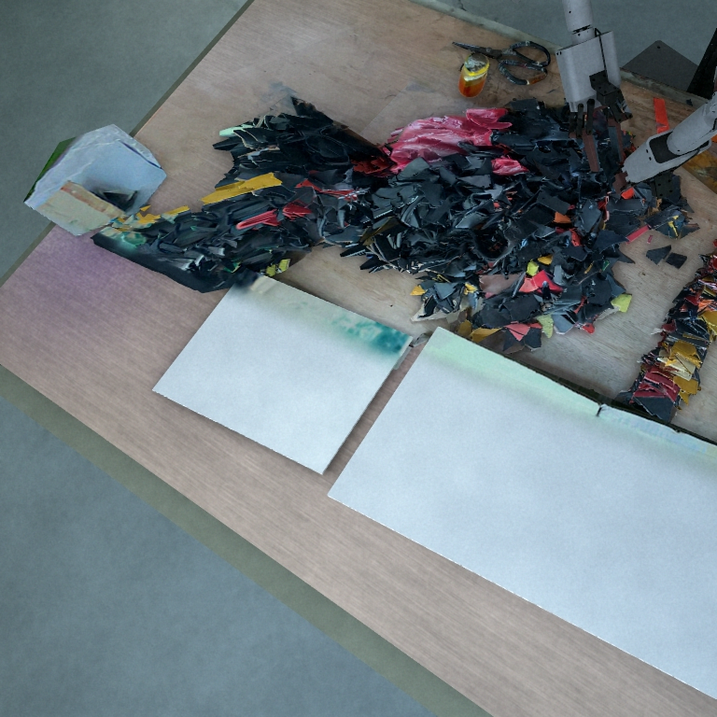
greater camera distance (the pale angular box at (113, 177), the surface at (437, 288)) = the pale angular box at (113, 177)
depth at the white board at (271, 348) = 48.0 inches
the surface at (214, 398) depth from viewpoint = 47.1 inches
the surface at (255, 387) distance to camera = 47.0 inches
